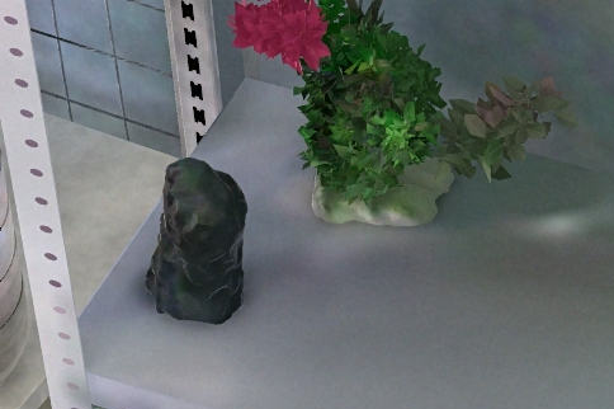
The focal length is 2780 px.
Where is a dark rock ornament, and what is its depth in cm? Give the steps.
Position in the image: (204, 240)
Opposite edges: (158, 234), (242, 248)
Apparent size = √((242 − 158)² + (248 − 234)²) = 85 px
Actual size ≈ 5.5 cm
Depth = focal length × actual size / apparent size = 2780 × 5.5 / 85 = 179.9 cm
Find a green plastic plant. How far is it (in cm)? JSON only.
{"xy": [358, 88], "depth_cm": 177.1}
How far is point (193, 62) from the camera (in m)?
1.941
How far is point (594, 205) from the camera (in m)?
1.864
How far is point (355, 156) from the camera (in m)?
1.827
